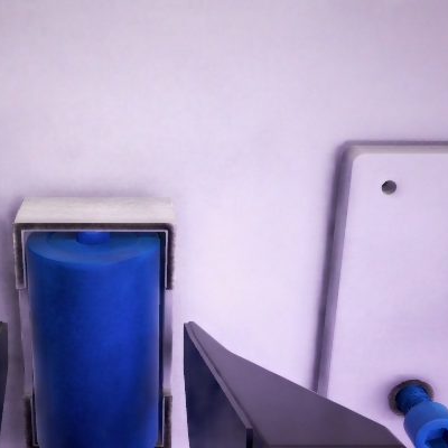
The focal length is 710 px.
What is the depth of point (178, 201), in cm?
19.0
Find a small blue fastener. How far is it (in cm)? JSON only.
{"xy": [430, 429], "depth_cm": 18.1}
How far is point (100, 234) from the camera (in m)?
0.171
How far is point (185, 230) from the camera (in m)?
0.192
